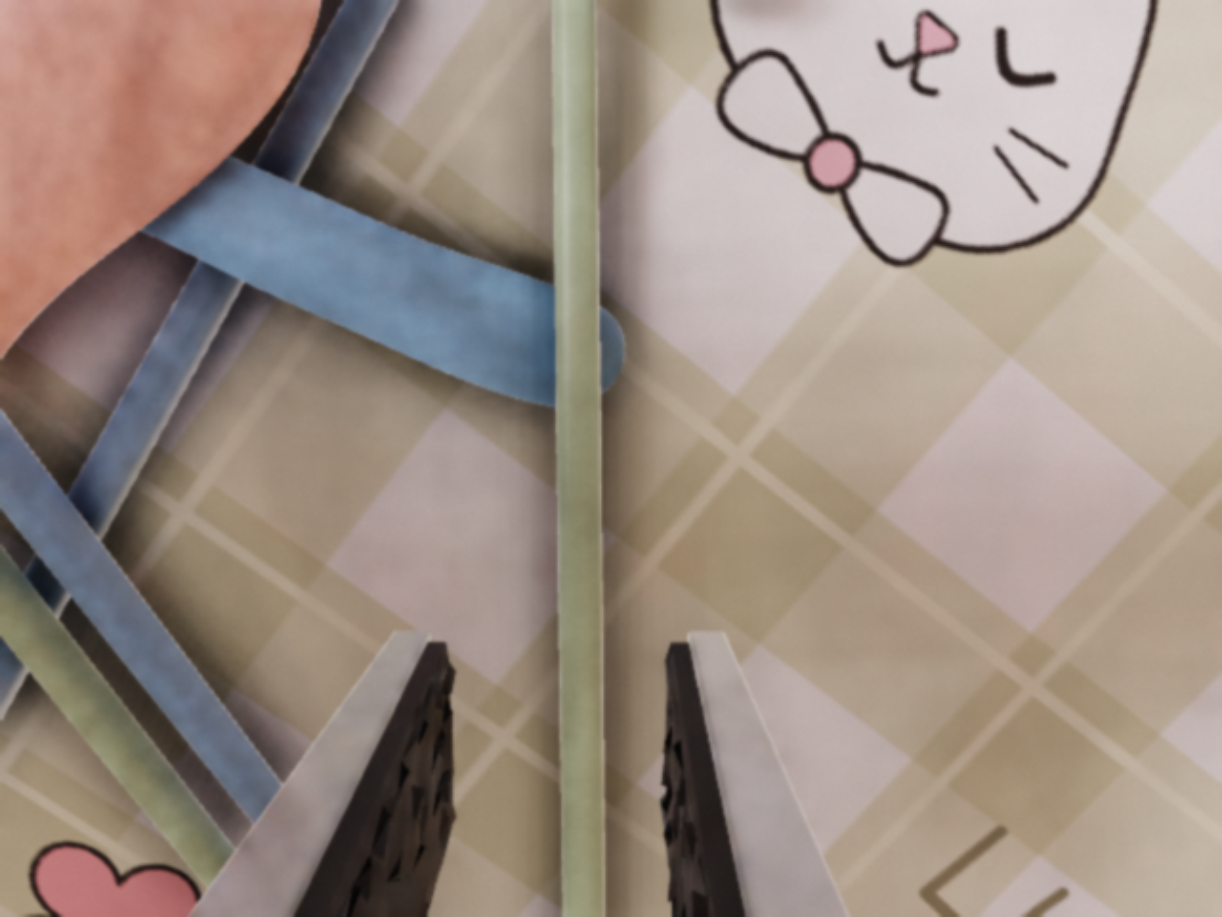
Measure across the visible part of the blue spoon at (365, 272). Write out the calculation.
Physical span ~ 1.6 cm
Edges: (344, 326), (385, 223)
Apparent span = sqrt((385 - 344)**2 + (326 - 223)**2) = 111 px
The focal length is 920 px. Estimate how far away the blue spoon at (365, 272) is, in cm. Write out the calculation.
Distance = focal length * physical span / apparent span = 920 * 1.6 / 111 = 13.3 cm
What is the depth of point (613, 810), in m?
0.163
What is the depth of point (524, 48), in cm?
13.6
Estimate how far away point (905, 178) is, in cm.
14.0
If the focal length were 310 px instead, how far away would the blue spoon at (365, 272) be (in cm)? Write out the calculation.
Distance = focal length * physical span / apparent span = 310 * 1.6 / 111 = 4.5 cm
